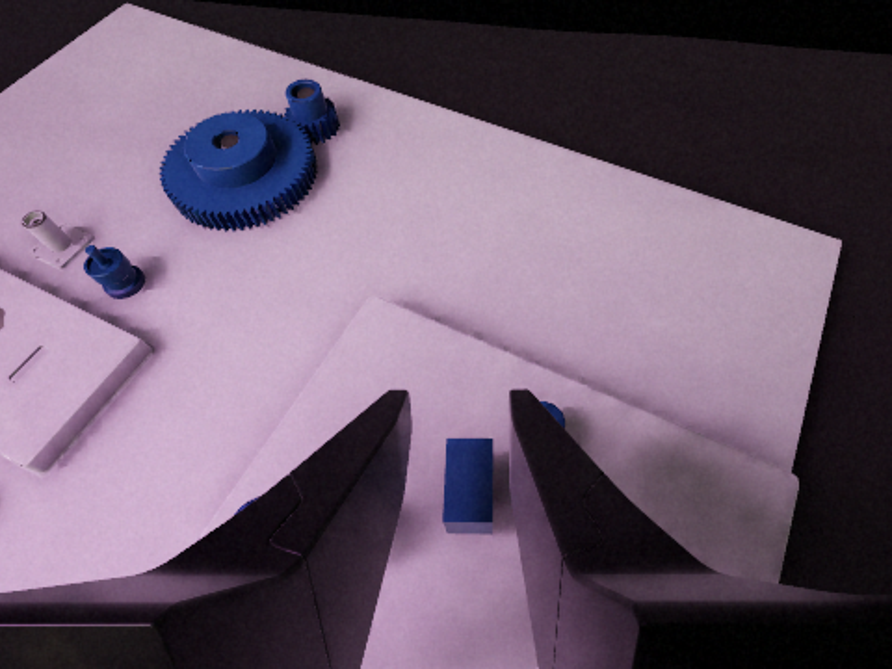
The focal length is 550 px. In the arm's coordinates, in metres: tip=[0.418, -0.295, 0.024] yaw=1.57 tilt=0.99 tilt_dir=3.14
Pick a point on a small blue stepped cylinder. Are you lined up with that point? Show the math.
Small blue stepped cylinder: at (108, 262)
Going straight down, the gripper lands at: (465, 449)
Gap right in the image ≈ -0.133 m
Gap up in the image ≈ 0.078 m
Image right, in the arm's axes = (cos(yaw), sin(yaw)) = (cos(1.57), sin(1.57)) = (0.001, 1.000)
Image up, in the arm's axes = (-sin(yaw), cos(yaw)) = (-1.000, 0.001)
Move = gap right × image right + gap up × image up = -0.133 × (0.001, 1.000) + 0.078 × (-1.000, 0.001) = (-0.078, -0.133) m
Goal = tip + move = (0.418, -0.295) + (-0.078, -0.133) = (0.340, -0.428) m
Length of the move = √((-0.078)² + (-0.133)²) = 0.154 m
Lined up (within 0.02 m)? 0.154 ≥ 0.02, so no
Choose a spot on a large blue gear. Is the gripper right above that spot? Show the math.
Large blue gear: at (231, 196)
Going straight down, the gripper lands at: (465, 449)
Gap right in the image ≈ -0.098 m
Gap up in the image ≈ 0.114 m
Image right, in the arm's axes = (cos(yaw), sin(yaw)) = (cos(1.57), sin(1.57)) = (0.001, 1.000)
Image up, in the arm's axes = (-sin(yaw), cos(yaw)) = (-1.000, 0.001)
Move = gap right × image right + gap up × image up = -0.098 × (0.001, 1.000) + 0.114 × (-1.000, 0.001) = (-0.114, -0.098) m
Goal = tip + move = (0.418, -0.295) + (-0.114, -0.098) = (0.304, -0.393) m
Length of the move = √((-0.114)² + (-0.098)²) = 0.150 m
Lined up (within 0.02 m)? 0.150 ≥ 0.02, so no
